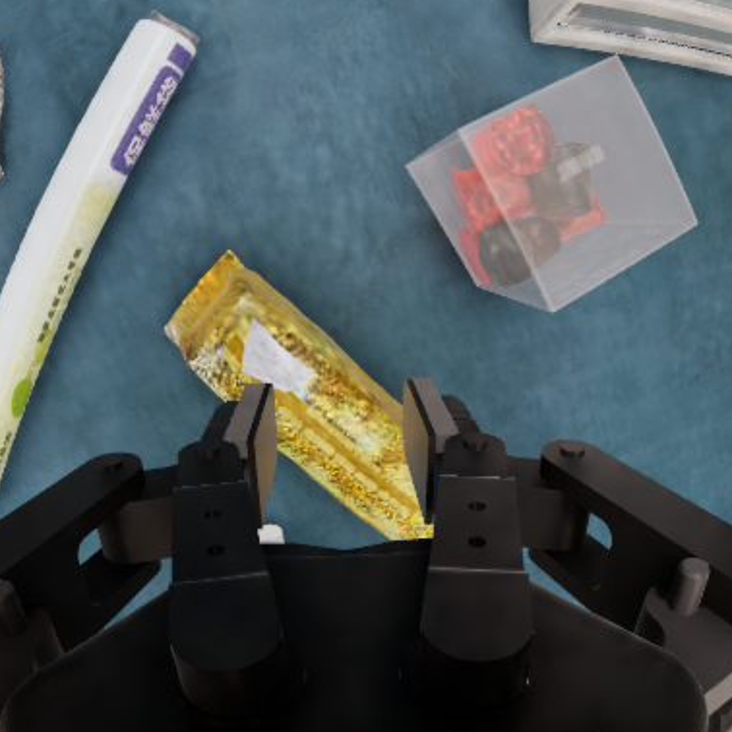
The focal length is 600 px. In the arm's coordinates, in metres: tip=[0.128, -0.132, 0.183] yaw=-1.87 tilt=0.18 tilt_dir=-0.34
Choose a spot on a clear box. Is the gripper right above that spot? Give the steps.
Clear box: at (535, 212)
Where the gripper would land: (334, 349)
Gap right in the picture ≈ 0.078 m
Gap up in the picture ≈ 0.061 m
Picture right, in the arm's axes = (cos(yaw), sin(yaw)) = (cos(-1.87), sin(-1.87)) = (-0.295, -0.956)
Picture up, in the arm's axes = (-sin(yaw), cos(yaw)) = (0.956, -0.295)
Move = gap right × picture right + gap up × picture up = 0.078 × (-0.295, -0.956) + 0.061 × (0.956, -0.295) = (0.035, -0.093) m
Goal = tip + move = (0.128, -0.132) + (0.035, -0.093) = (0.163, -0.225) m
Length of the move = √(0.035² + (-0.093)²) = 0.099 m
Lined up (within 0.02 m)? 0.099 ≥ 0.02, so no
